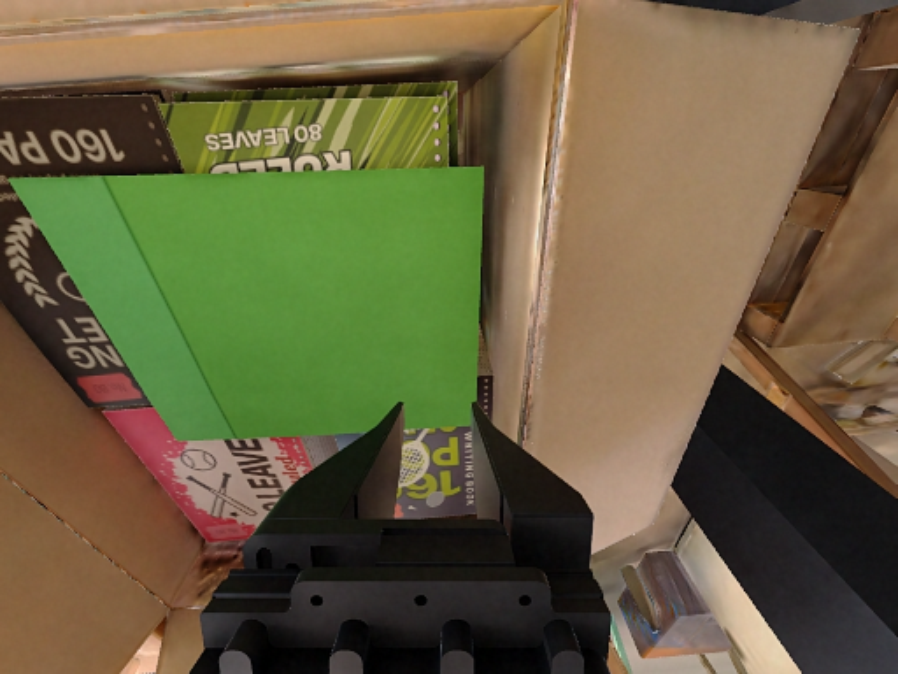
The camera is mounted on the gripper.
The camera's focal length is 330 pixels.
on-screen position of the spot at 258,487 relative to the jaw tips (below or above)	below
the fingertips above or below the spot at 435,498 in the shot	above
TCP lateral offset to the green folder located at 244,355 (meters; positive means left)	0.145
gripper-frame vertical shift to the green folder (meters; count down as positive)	-0.008
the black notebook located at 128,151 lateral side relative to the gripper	left
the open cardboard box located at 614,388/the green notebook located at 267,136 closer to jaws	open cardboard box
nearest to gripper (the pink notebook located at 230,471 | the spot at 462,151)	pink notebook located at 230,471
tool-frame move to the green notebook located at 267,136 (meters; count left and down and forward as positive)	(0.091, -0.138, 0.042)
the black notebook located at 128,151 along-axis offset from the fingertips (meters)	0.042
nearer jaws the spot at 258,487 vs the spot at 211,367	spot at 211,367
